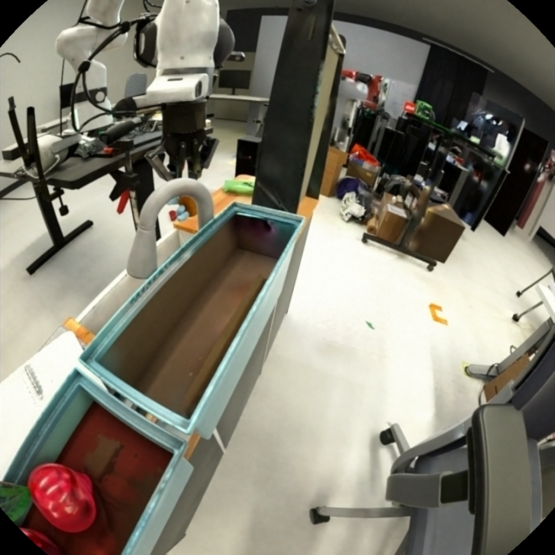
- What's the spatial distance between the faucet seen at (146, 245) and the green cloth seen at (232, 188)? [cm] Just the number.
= 51.4
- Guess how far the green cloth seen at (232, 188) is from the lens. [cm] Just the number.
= 69.3
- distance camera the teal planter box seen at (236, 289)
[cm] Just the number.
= 28.8
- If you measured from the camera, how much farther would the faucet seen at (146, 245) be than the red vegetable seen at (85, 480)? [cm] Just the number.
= 14.7
